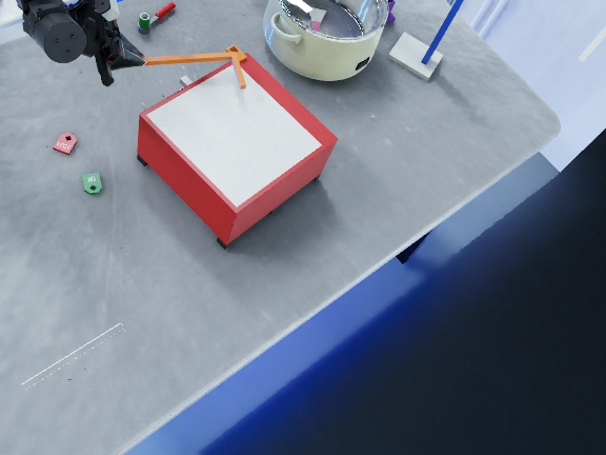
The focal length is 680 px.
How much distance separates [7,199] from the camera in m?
1.144

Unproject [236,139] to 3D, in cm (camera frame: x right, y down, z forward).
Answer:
(-11.4, -15.0, 115.5)

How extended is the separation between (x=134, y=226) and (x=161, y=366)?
0.253 m

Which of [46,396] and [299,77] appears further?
[299,77]

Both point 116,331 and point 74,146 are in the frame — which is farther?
point 74,146

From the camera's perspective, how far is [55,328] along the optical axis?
1.061 m

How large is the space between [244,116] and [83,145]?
0.995 ft

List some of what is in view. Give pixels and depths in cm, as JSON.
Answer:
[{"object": "bar", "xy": [184, 60], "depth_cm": 116.5}, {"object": "beige pot", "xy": [350, 59], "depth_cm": 137.9}, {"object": "stand", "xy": [420, 63], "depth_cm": 152.8}, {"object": "chest", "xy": [208, 156], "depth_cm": 112.5}]

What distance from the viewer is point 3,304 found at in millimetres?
1058

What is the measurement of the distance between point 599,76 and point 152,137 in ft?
5.494

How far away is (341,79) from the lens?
1433mm

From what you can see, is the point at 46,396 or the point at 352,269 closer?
the point at 46,396

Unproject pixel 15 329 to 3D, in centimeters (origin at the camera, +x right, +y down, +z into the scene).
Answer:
(-44.4, 15.7, 104.5)

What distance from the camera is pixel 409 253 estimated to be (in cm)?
210.9

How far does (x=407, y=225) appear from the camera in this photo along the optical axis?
1.320m

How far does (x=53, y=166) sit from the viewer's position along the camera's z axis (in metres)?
1.194

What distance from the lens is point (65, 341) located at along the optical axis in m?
1.055

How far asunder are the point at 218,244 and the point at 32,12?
0.473 metres
